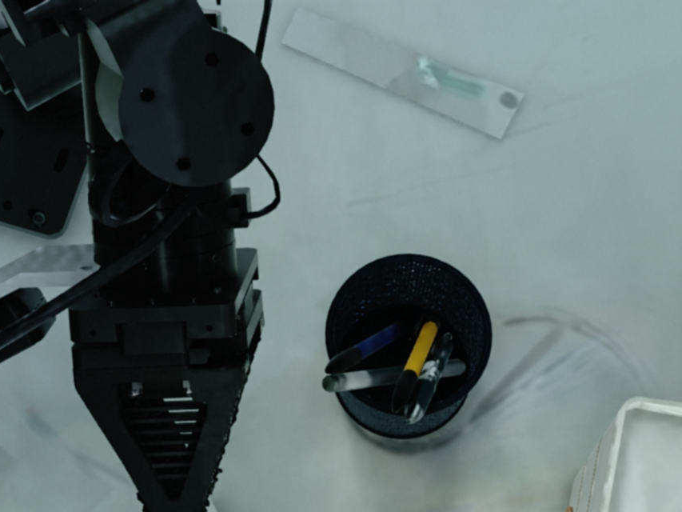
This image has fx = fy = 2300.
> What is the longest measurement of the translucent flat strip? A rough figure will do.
14 centimeters
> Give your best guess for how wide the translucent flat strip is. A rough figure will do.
3 centimeters
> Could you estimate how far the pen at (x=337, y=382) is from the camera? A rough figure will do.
118 centimeters
